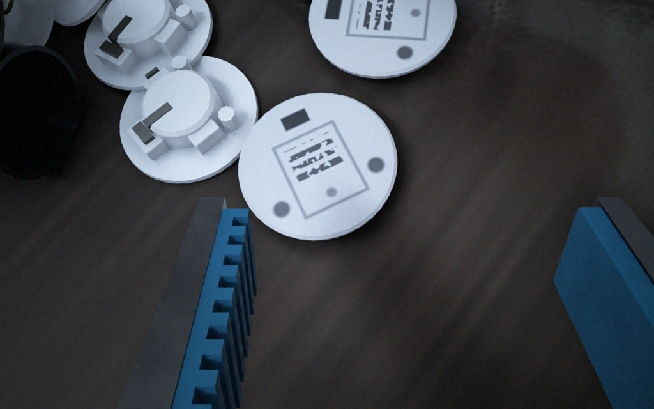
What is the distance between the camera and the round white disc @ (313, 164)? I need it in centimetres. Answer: 13.2
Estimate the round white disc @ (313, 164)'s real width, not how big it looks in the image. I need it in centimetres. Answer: 3.8
